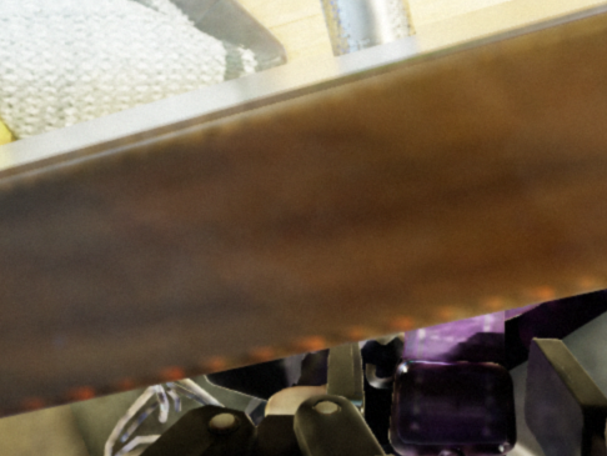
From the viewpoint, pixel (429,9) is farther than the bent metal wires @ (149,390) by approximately 729 millimetres.
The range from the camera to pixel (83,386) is 42 millimetres.
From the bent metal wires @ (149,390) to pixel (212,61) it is 729 millimetres.
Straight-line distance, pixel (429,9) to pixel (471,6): 59 millimetres.
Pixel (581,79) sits 35 millimetres from the camera.
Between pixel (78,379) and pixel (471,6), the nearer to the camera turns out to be pixel (78,379).
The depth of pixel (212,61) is 892 millimetres.
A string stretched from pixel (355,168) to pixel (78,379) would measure 22 millimetres.
